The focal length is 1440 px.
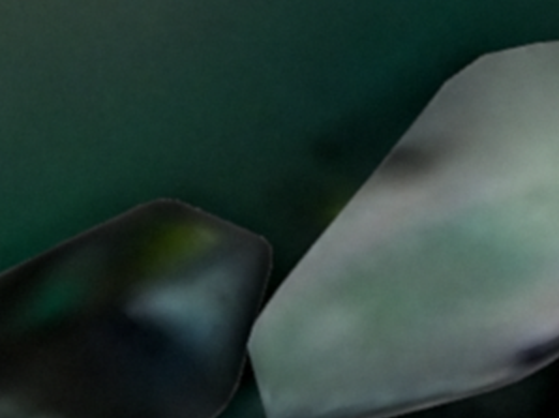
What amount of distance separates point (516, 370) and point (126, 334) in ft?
0.324

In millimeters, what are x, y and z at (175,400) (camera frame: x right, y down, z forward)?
(-25, 46, 342)

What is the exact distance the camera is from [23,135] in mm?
409

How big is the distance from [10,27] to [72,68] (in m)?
0.024

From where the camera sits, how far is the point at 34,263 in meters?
0.364

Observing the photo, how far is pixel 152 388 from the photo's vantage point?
0.340 meters

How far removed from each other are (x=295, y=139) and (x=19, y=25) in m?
0.090

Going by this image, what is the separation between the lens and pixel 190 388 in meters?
0.344

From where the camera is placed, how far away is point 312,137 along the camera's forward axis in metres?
0.425

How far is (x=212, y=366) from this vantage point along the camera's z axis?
349mm

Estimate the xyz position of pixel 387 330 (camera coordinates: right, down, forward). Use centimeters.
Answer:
(2.6, 2.9, 34.2)

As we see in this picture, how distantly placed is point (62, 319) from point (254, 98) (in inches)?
4.32

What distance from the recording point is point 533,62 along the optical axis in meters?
0.406

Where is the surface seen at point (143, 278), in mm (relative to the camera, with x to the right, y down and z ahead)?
(-34, 17, 357)

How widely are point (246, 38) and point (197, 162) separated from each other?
0.169 ft

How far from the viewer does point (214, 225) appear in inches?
14.80

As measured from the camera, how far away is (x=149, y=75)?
42.9cm

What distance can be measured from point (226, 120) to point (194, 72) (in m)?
0.020
